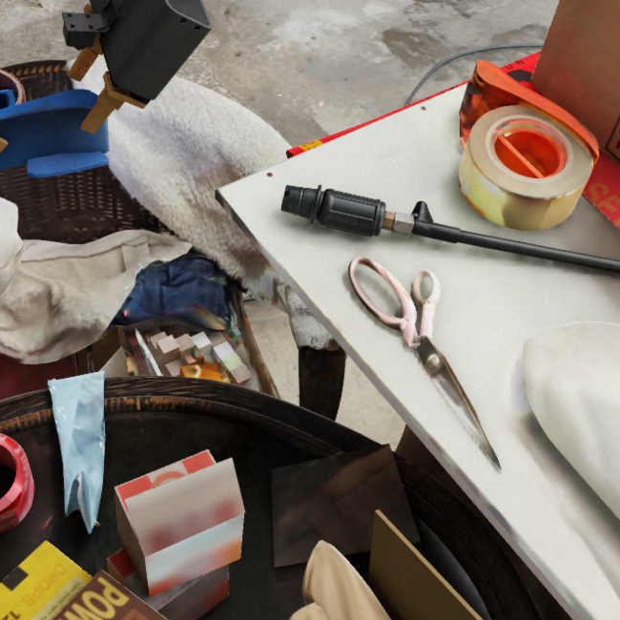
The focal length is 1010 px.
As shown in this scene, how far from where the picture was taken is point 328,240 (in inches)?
38.25

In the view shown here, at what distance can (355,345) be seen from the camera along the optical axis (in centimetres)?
90.4

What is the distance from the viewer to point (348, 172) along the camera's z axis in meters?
1.027

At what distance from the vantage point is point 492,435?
864 mm

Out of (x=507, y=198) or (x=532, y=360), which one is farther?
(x=507, y=198)

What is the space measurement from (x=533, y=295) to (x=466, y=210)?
0.116m

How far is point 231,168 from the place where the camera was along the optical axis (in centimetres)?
137.2

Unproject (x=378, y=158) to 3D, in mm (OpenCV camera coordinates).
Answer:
(70, -156, 1043)

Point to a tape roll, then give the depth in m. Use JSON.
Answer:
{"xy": [505, 138], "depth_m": 1.011}

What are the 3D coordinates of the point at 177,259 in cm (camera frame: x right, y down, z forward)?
(-18.2, -7.0, 139.7)

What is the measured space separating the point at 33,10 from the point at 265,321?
117.0 centimetres

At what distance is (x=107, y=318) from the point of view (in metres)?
1.333

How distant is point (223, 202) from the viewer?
991 mm

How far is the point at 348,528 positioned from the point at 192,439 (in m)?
0.197

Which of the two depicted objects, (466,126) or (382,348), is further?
(466,126)

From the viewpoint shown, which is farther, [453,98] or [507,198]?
[453,98]

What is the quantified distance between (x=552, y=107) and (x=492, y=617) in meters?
0.515

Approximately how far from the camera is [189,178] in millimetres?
1385
